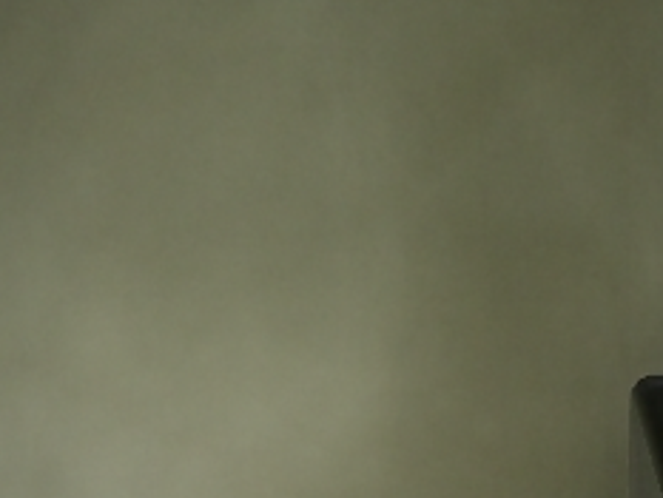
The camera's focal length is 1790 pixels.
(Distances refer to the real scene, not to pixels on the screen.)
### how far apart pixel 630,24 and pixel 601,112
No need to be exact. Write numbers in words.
one centimetre

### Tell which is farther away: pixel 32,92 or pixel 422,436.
pixel 32,92

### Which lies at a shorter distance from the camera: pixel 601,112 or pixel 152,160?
pixel 601,112

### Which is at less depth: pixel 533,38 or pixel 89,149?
pixel 533,38

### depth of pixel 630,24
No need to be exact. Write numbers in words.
twenty centimetres

